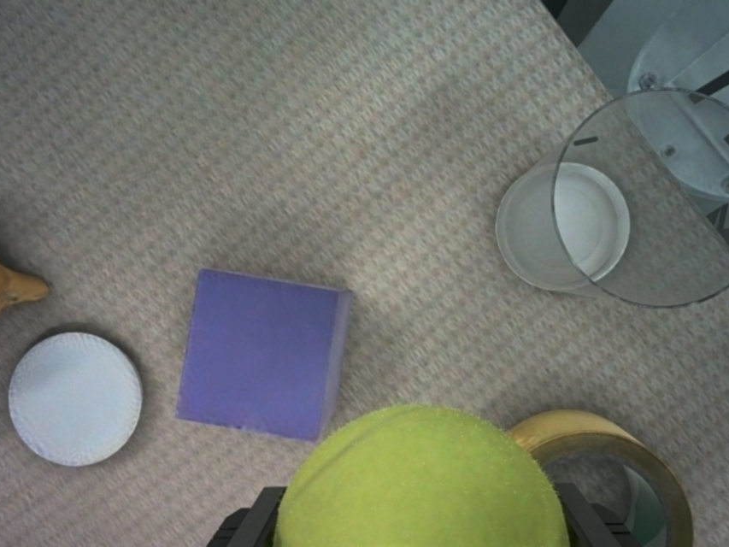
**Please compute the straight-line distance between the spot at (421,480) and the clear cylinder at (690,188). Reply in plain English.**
209 millimetres

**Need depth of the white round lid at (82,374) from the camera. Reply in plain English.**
354 millimetres, roughly.

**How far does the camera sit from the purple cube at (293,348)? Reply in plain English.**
Estimated at 288 millimetres.

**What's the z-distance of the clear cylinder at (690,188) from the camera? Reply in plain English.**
The depth is 256 millimetres.

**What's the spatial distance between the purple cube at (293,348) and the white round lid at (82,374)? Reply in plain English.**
Best guess: 146 millimetres.

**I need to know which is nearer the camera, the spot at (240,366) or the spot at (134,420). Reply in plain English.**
The spot at (240,366), by the look of it.

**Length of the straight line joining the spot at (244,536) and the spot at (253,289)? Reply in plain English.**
Roughly 177 millimetres in a straight line.

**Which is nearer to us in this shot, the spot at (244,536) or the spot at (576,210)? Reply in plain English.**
It looks like the spot at (244,536) is nearer.

